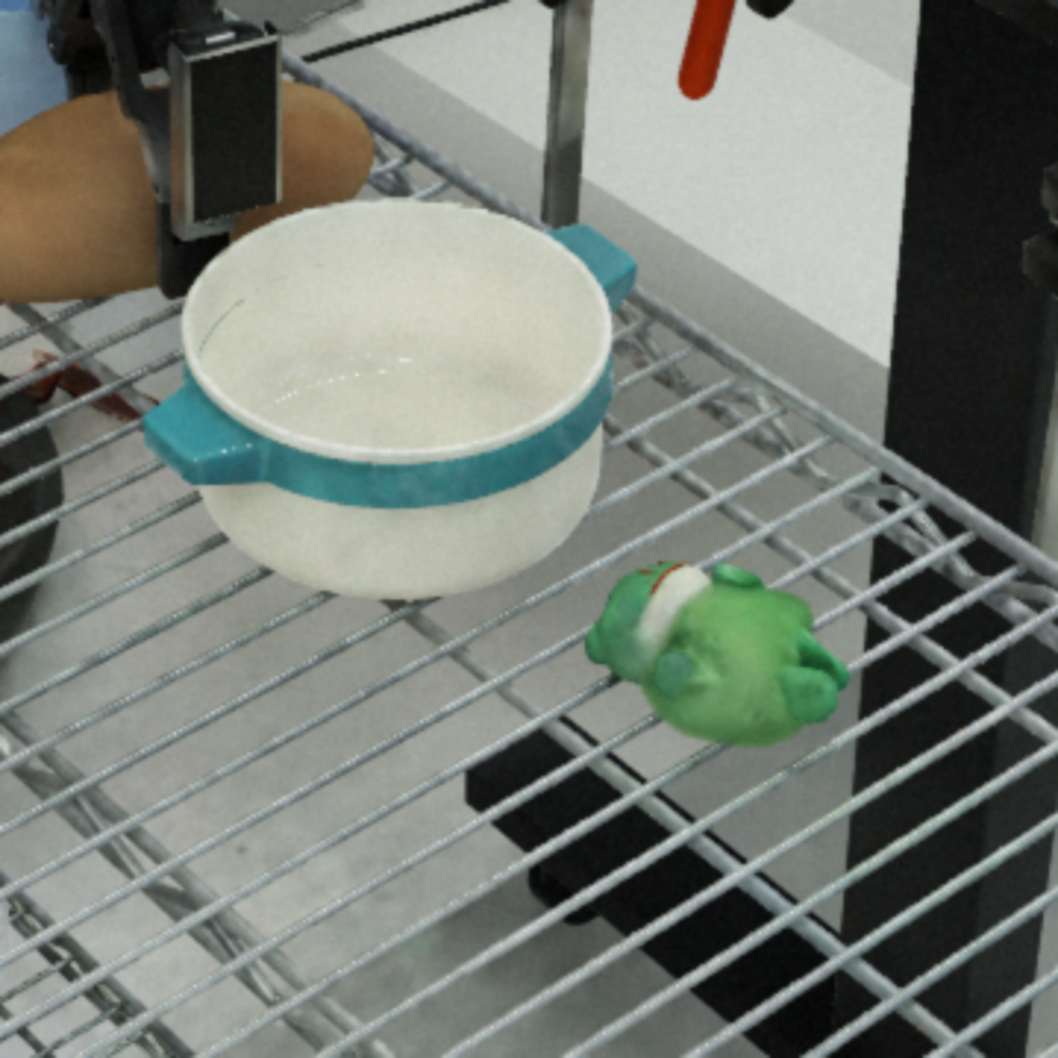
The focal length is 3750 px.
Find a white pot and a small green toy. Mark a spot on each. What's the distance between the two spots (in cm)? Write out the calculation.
White pot: pixel (442, 324), depth ≈ 115.0 cm
Small green toy: pixel (668, 639), depth ≈ 102.3 cm
Offset in the image plane ≈ 11.2 cm
Depth offset = 115.0 − 102.3 = 12.7 cm
Straight-line distance = √(offset in the image plane² + depth offset²) = √(11.2² + 12.7²) = 16.9 cm
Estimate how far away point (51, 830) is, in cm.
204.8
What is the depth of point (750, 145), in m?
2.577
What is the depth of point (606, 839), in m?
1.906
